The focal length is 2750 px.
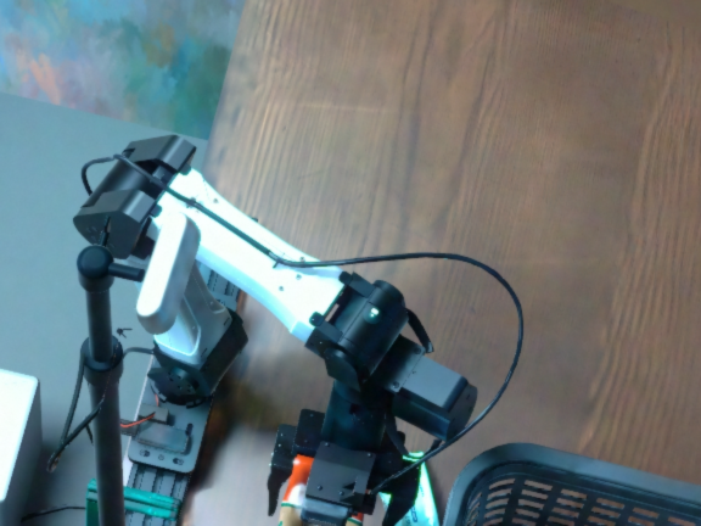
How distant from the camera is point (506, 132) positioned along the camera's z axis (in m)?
3.026

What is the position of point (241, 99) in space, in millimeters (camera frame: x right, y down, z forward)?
(-119, -179, 3013)

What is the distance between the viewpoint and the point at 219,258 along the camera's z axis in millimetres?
2443

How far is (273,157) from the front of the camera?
298.8 centimetres

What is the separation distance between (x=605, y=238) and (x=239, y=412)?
448 mm

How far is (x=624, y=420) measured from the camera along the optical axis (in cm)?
290.5

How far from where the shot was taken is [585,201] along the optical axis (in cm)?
300.1

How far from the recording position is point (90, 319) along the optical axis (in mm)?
2045

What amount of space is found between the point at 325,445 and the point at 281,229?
47.1cm

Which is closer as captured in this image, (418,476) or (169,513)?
(418,476)

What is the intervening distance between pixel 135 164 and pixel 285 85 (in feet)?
2.081

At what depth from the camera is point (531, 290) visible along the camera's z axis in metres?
2.954

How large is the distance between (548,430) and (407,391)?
0.455m

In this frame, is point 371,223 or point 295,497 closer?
point 295,497

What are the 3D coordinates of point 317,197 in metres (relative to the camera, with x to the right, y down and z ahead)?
(-0.036, -0.070, 2.974)

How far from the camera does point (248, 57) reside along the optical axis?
303.3 cm

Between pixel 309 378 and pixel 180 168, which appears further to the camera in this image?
pixel 309 378
